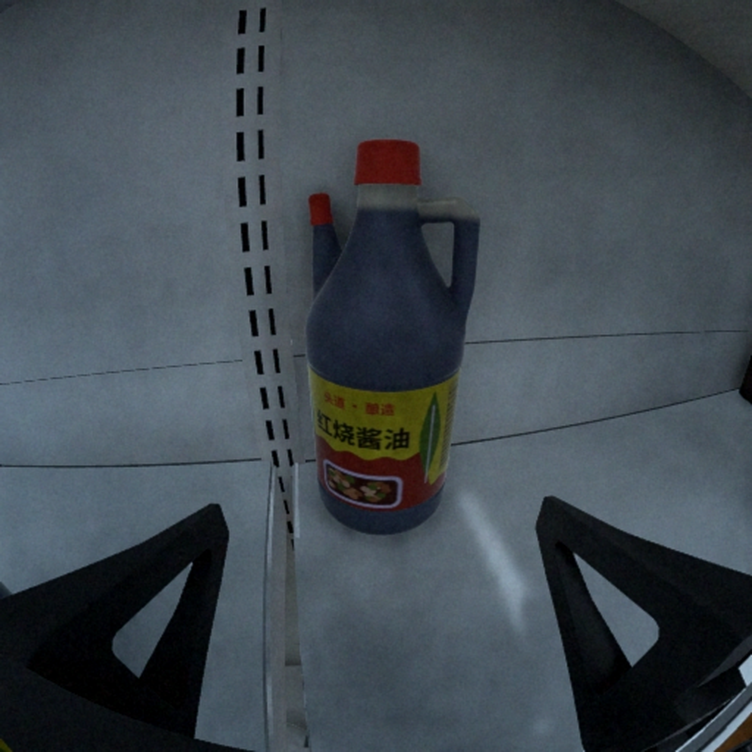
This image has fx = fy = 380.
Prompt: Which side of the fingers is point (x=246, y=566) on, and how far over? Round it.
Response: left: 8 centimetres

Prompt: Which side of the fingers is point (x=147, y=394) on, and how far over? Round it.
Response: left: 17 centimetres

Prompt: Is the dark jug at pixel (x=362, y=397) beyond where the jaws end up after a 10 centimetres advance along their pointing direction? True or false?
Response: false

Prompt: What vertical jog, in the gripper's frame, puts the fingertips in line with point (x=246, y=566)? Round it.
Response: down: 10 centimetres

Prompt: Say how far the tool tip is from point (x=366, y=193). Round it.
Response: around 14 centimetres

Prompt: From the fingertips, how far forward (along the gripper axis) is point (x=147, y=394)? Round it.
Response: around 14 centimetres

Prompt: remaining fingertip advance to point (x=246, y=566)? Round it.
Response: around 6 centimetres

